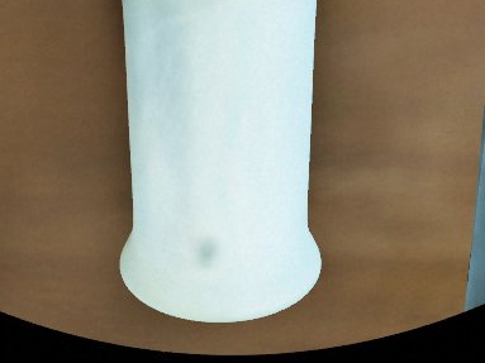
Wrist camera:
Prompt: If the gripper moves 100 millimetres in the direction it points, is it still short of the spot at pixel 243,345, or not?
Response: No.

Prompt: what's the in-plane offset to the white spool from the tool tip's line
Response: 0 millimetres to the right / 11 millimetres down.

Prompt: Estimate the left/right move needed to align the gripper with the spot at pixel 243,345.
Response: 3 millimetres to the right.

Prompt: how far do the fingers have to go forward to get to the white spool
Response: 13 millimetres.

